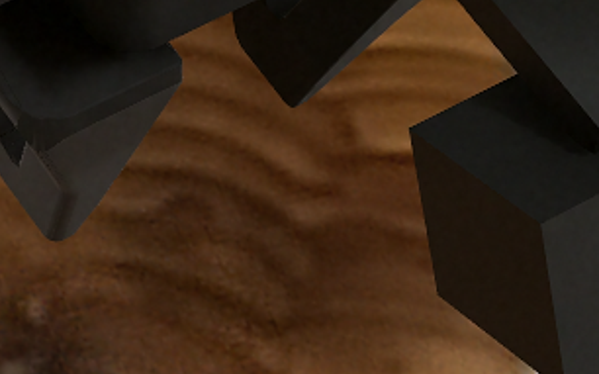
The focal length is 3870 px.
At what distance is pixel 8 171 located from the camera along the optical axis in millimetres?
515

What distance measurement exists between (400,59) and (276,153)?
0.026 metres

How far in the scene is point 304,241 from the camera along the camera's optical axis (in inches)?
22.29

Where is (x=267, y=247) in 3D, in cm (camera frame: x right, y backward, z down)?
(-0.5, -56.5, 0.9)

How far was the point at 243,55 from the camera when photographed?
22.99 inches

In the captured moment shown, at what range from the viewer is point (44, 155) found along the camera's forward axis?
45.0 cm

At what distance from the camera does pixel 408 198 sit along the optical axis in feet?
1.878

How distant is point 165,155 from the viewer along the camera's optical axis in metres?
0.572

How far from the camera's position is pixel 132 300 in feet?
1.828

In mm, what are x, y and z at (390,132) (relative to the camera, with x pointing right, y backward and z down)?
(14, -579, -8)

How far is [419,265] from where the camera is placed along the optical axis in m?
0.566

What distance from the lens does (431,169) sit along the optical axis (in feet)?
1.329

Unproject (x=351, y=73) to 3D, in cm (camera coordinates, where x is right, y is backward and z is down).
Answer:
(0.8, -58.4, -1.7)
